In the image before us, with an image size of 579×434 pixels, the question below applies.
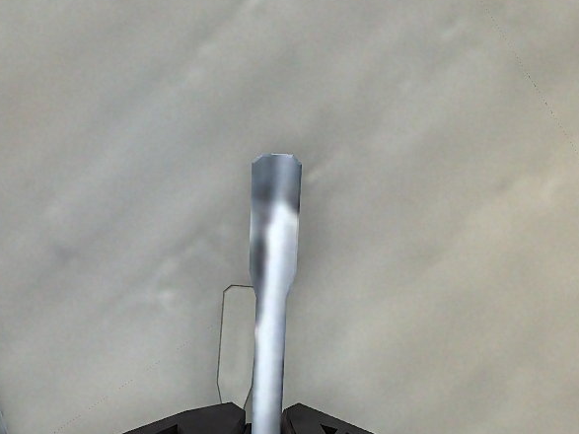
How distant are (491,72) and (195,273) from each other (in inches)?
2.78

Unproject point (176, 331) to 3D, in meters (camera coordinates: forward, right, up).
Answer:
(0.152, -0.023, -0.024)

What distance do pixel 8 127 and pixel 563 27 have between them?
109 millimetres

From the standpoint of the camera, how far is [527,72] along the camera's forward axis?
0.465 ft

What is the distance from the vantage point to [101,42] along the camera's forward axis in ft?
0.461

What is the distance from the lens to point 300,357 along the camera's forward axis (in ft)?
0.502

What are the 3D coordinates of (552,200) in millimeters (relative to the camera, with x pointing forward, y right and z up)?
(147, 53, 3)

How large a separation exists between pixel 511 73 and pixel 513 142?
0.013m

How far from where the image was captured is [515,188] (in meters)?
0.146

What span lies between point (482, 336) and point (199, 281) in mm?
60

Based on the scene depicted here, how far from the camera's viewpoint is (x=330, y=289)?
15.0 cm

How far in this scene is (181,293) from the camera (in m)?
0.150

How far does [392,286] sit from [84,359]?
0.066 metres

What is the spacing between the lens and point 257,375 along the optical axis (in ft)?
0.397

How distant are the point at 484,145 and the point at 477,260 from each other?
23 millimetres

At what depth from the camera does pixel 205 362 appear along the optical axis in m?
0.153

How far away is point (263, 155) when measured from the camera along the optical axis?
0.114 metres

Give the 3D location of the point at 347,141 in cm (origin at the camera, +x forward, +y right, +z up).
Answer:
(14.4, 1.1, 1.5)
